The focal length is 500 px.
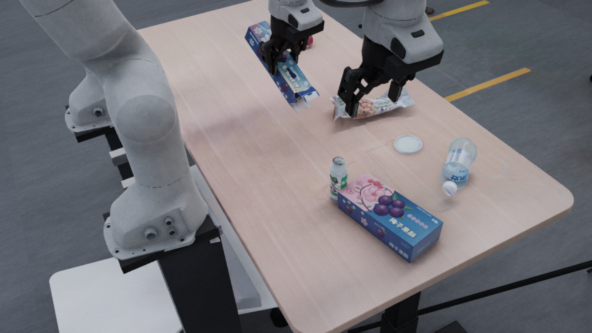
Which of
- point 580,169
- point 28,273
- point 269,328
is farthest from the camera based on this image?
point 580,169

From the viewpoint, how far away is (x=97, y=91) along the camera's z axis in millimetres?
1329

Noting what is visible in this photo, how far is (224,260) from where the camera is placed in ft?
3.812

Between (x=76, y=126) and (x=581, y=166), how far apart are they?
202.8 cm

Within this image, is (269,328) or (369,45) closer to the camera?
(369,45)

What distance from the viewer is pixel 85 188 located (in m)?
2.252

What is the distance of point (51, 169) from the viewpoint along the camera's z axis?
7.750 feet

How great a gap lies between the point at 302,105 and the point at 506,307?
103.3 centimetres

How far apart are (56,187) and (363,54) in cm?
191.5

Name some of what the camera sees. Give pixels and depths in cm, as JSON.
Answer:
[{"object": "white round disc", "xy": [399, 143], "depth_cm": 126.7}, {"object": "white bottle", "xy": [336, 171], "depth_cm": 105.9}, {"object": "clear bottle", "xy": [466, 150], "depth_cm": 114.5}]

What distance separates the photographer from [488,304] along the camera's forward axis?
67.01 inches

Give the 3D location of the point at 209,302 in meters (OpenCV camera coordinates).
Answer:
(-0.212, 0.334, 1.227)

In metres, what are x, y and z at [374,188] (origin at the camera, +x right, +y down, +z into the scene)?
(0.169, 0.047, 1.081)

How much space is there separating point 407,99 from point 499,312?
0.835 m

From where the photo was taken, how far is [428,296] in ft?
5.703

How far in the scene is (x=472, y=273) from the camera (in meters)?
1.800

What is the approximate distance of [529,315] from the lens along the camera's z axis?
1.665 metres

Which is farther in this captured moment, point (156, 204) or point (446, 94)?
point (446, 94)
